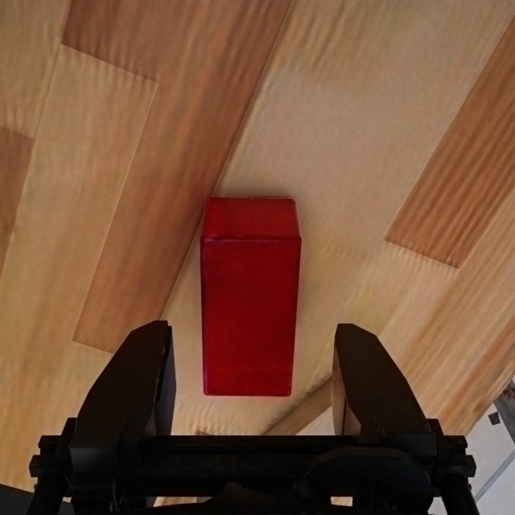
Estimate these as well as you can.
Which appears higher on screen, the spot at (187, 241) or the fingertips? the spot at (187, 241)
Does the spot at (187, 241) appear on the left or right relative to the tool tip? left
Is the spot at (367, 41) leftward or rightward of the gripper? right
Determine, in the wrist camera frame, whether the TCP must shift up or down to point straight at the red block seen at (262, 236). up
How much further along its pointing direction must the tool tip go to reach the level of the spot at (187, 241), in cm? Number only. 4
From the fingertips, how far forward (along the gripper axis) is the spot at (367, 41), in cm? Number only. 4
